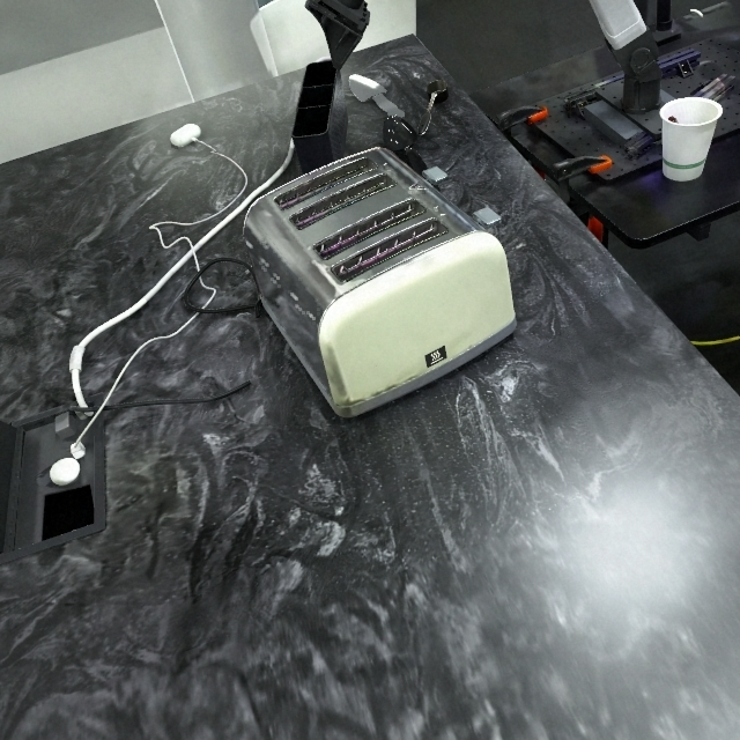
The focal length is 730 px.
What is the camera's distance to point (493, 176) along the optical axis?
3.851ft

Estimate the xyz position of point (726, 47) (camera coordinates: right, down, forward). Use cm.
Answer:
(71.1, -64.2, 146.1)

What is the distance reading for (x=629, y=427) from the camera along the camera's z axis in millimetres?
804

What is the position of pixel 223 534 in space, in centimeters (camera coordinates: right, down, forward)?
(-16.1, 18.1, 80.6)

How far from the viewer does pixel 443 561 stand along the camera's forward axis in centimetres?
73.6

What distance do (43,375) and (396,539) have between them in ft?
1.94

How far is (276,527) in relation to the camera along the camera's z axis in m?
0.80

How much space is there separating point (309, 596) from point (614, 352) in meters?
0.46

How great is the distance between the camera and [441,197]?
2.873 ft

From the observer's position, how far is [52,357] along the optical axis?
1067mm

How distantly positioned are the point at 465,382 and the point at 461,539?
21.4cm

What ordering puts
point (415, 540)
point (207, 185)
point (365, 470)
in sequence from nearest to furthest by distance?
1. point (415, 540)
2. point (365, 470)
3. point (207, 185)

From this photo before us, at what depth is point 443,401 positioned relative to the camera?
2.875 feet

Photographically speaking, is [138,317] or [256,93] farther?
[256,93]

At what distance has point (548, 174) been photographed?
1.32 meters

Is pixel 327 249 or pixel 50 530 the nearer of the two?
pixel 327 249

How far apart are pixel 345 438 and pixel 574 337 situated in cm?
31.1

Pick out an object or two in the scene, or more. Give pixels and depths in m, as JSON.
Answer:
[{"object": "black cable", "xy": [258, 311], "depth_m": 1.025}, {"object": "white round plug", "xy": [59, 474], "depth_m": 0.910}, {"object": "white paper cup", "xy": [698, 115], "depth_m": 1.194}, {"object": "dark utensil", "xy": [434, 91], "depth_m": 1.383}]
